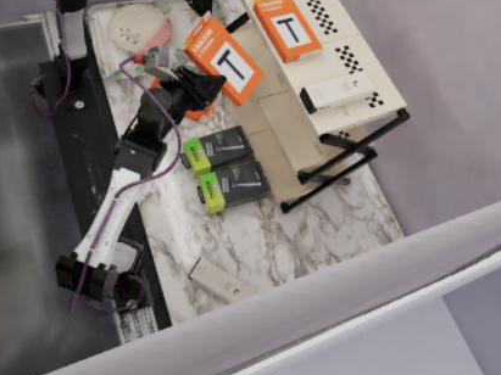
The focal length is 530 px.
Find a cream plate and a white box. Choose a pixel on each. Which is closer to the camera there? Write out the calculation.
Cream plate: pixel (137, 33), depth ≈ 171.9 cm
White box: pixel (319, 102), depth ≈ 116.2 cm
Depths: 116.2 < 171.9
Closer: white box
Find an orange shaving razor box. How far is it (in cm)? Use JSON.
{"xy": [239, 71], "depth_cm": 116.2}
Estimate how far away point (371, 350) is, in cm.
138.0
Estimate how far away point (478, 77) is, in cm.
115.6
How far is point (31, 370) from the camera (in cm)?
119.3
